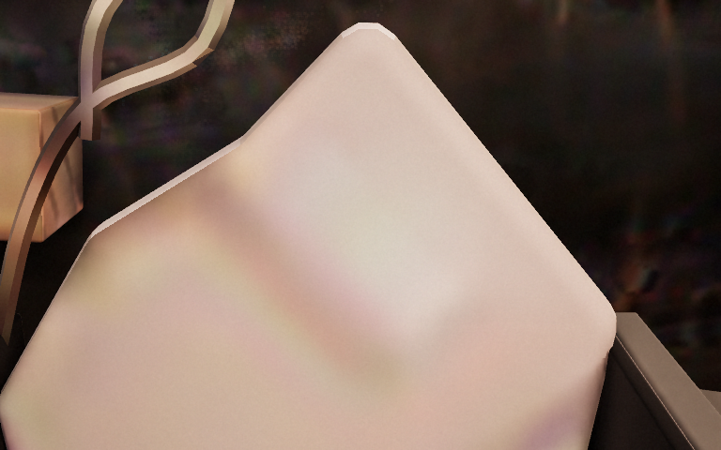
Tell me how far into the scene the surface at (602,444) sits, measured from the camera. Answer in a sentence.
The surface at (602,444) appears at a camera distance of 76 mm.
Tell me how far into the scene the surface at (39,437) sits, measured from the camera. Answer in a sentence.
The surface at (39,437) appears at a camera distance of 76 mm.
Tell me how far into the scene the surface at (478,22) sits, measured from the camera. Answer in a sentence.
The surface at (478,22) appears at a camera distance of 208 mm.
